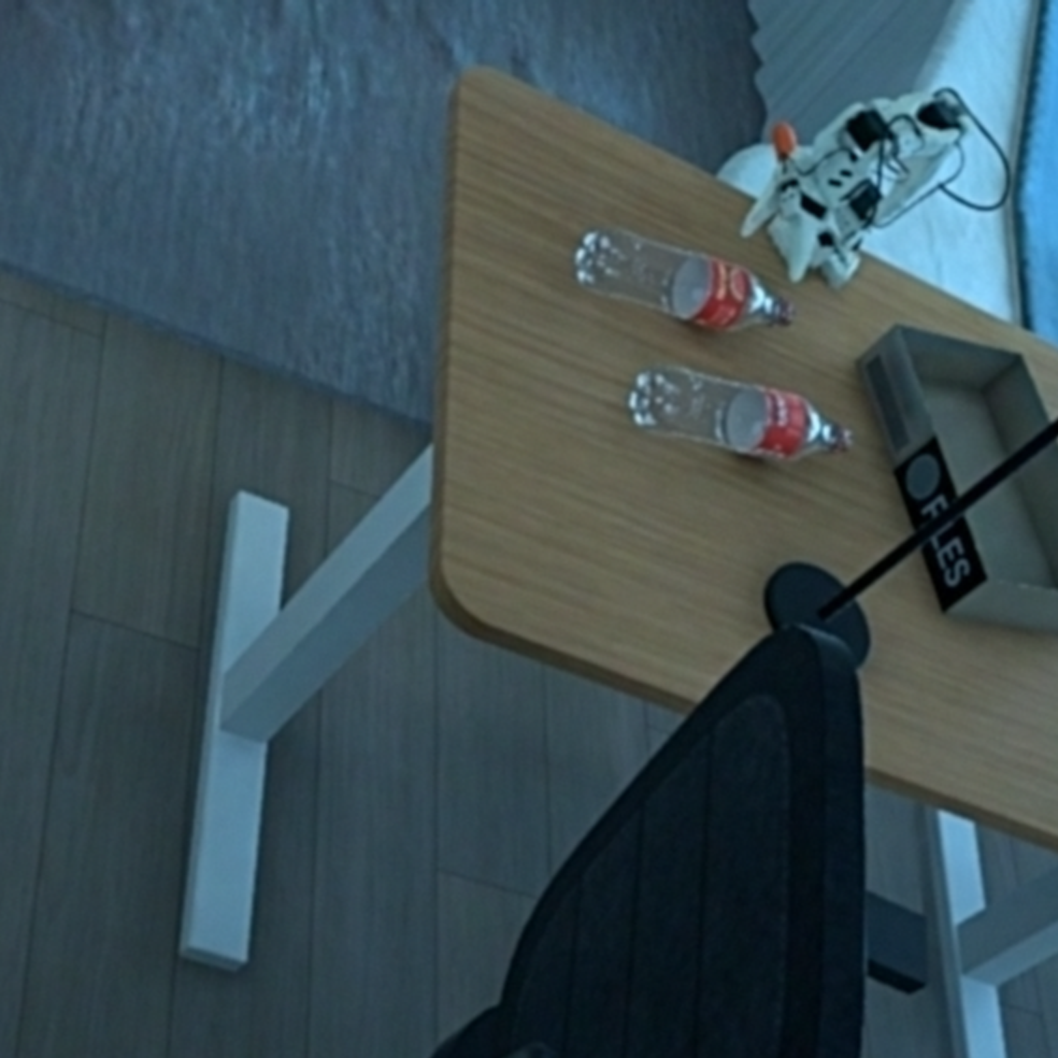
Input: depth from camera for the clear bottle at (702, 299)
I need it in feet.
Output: 6.9
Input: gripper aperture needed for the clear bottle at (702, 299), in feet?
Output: 0.2
